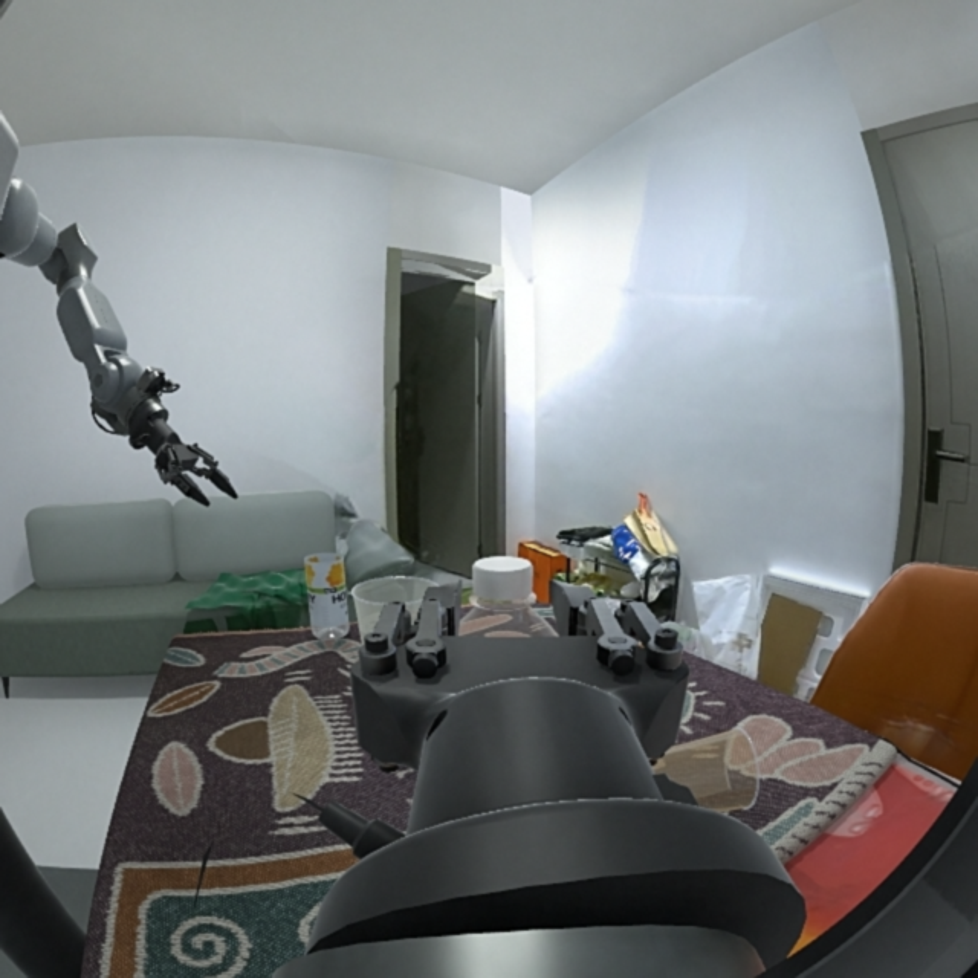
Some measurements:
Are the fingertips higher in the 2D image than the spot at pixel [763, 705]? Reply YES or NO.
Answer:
YES.
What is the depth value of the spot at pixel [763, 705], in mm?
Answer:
439 millimeters.
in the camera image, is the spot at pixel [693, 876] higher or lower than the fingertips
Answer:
Lower.
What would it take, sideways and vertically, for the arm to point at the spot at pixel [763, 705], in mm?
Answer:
Right 300 millimeters, down 214 millimeters.
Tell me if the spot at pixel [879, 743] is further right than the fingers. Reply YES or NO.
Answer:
YES.
